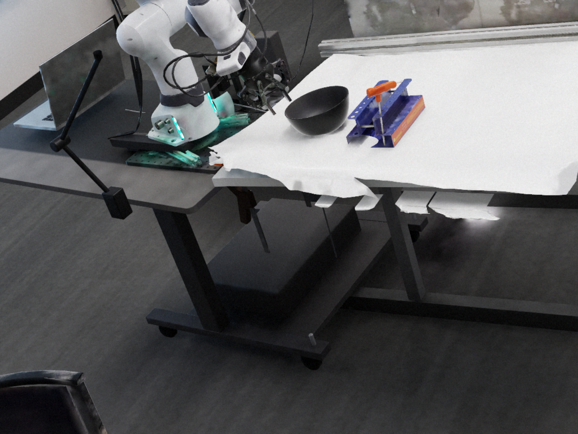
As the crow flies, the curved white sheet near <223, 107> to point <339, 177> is 0.7 m.
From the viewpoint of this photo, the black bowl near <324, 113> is 2.3 m away.
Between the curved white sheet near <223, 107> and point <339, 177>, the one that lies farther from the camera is the curved white sheet near <223, 107>.
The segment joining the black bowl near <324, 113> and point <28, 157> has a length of 1.2 m.
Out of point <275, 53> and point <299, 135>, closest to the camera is point <299, 135>.
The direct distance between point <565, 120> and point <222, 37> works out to 0.8 m.
